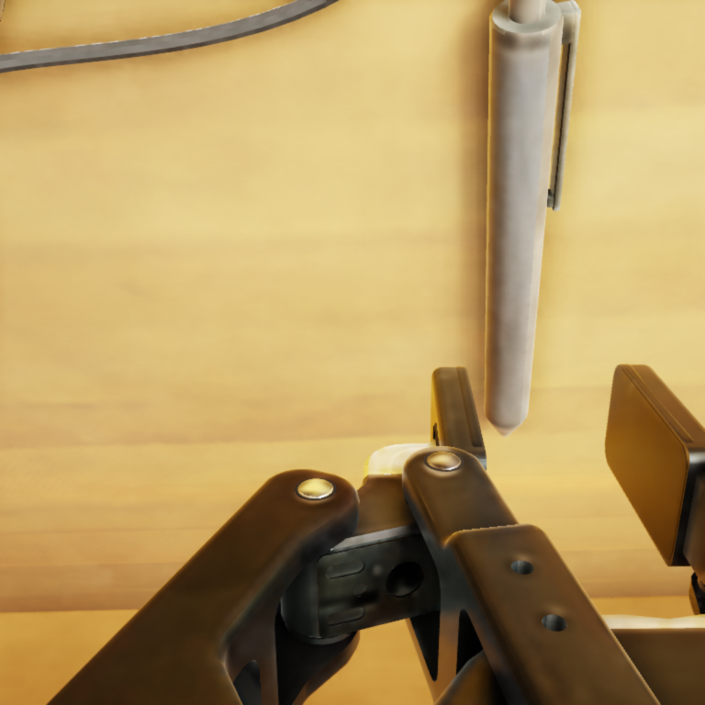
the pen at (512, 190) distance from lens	16.1 cm.
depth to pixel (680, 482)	13.1 cm.
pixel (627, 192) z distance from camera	17.8 cm.
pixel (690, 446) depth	12.8 cm.
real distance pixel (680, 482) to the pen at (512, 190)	6.4 cm.
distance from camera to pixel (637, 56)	15.2 cm.
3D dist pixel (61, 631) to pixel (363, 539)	30.5 cm.
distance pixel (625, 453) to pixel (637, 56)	7.3 cm.
